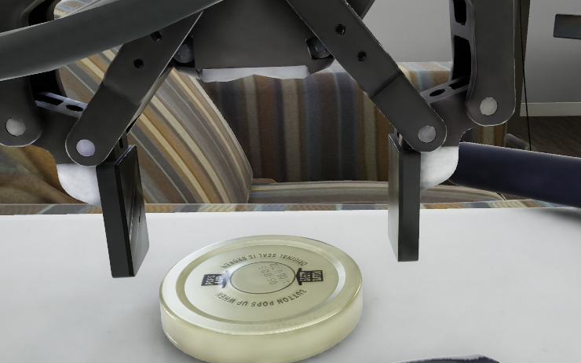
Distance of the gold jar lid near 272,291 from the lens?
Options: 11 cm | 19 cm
19 cm
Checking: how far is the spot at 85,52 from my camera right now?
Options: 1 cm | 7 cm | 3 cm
7 cm
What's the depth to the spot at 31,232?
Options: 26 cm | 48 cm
26 cm
